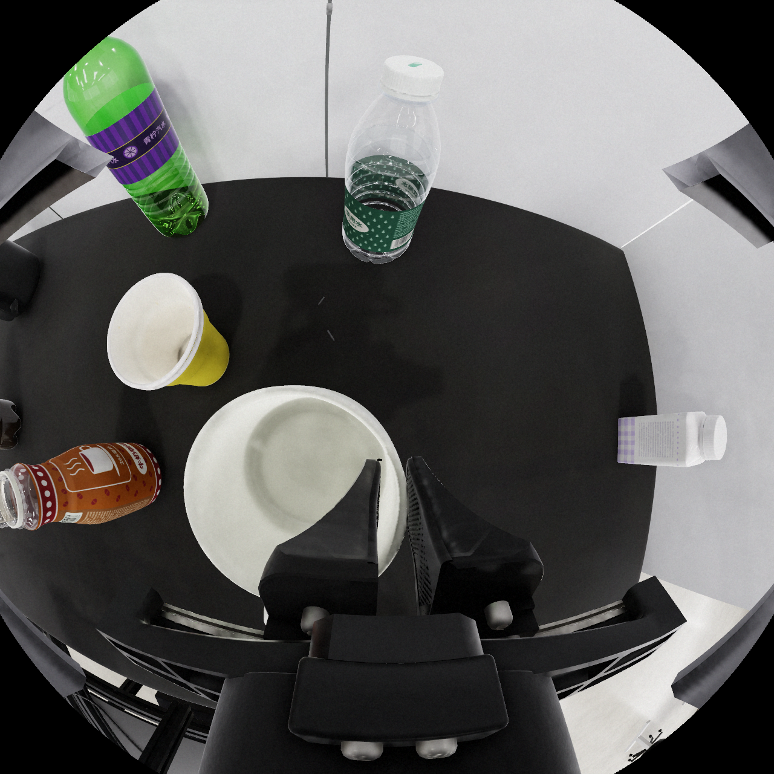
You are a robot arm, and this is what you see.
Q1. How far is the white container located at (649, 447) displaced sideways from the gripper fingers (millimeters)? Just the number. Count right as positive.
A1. 266

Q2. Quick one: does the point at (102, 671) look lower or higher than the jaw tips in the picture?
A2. lower

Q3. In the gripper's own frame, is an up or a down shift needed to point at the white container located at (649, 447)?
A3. down

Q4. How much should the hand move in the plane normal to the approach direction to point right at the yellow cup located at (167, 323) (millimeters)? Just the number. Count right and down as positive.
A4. -171, -58

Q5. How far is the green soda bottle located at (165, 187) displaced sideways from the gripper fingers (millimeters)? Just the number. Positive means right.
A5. -182

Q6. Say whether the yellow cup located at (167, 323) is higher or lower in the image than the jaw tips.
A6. higher

